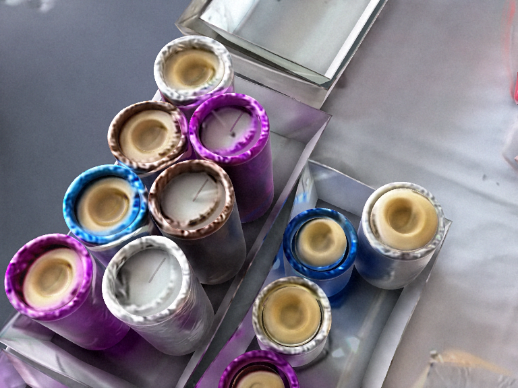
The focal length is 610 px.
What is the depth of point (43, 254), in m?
0.363
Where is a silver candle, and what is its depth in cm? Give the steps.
Pixel: (392, 241)
Edge pixels: (358, 226), (437, 246)
Apparent span = sqrt((437 - 358)^2 + (246 - 226)^2) = 81 px
Physical span: about 5.1 cm
Distance from the camera = focal length * physical span / apparent span = 610 * 5.1 / 81 = 38.4 cm
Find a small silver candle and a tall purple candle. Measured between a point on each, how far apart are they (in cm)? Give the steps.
Small silver candle: at (293, 310), depth: about 39.8 cm
Tall purple candle: at (65, 280), depth: about 36.3 cm
Gap across the image: about 14.0 cm
Depth gap = 39.8 - 36.3 = 3.5 cm
Total distance = sqrt(gap across the image^2 + depth gap^2) = sqrt(14.0^2 + 3.5^2) = 14.4 cm
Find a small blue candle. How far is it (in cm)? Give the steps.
Pixel: (315, 236)
Edge pixels: (284, 230), (354, 264)
Apparent span = sqrt((354 - 284)^2 + (264 - 230)^2) = 78 px
Physical span: about 5.1 cm
Distance from the camera = focal length * physical span / apparent span = 610 * 5.1 / 78 = 39.9 cm
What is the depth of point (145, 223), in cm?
37.1
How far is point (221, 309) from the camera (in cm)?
43.4
